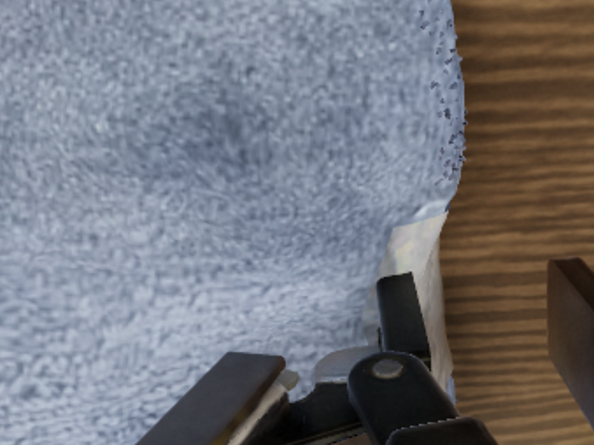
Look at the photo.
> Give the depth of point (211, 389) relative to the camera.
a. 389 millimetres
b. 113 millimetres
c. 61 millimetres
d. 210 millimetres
b. 113 millimetres
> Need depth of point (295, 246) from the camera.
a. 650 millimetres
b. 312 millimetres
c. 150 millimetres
c. 150 millimetres
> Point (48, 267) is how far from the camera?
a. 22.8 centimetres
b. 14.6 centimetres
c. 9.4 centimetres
b. 14.6 centimetres
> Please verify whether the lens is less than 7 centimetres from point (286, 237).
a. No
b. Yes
a. No
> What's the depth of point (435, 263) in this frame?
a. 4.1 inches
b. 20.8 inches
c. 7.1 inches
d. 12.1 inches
c. 7.1 inches
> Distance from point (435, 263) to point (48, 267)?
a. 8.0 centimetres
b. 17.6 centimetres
a. 8.0 centimetres
